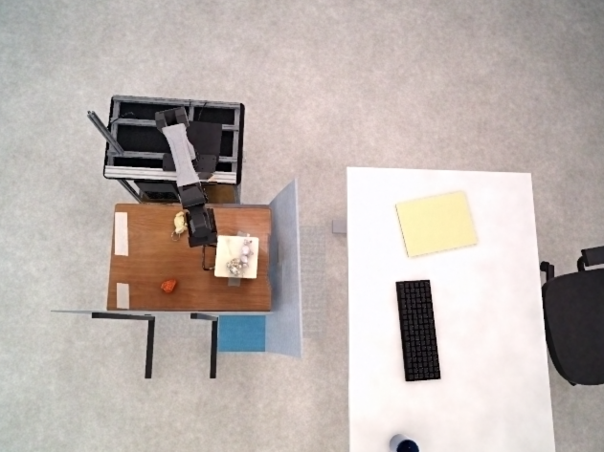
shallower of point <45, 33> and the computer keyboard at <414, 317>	the computer keyboard at <414, 317>
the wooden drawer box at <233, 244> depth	1.80 meters
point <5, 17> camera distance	2.69 meters
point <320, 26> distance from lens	2.85 meters
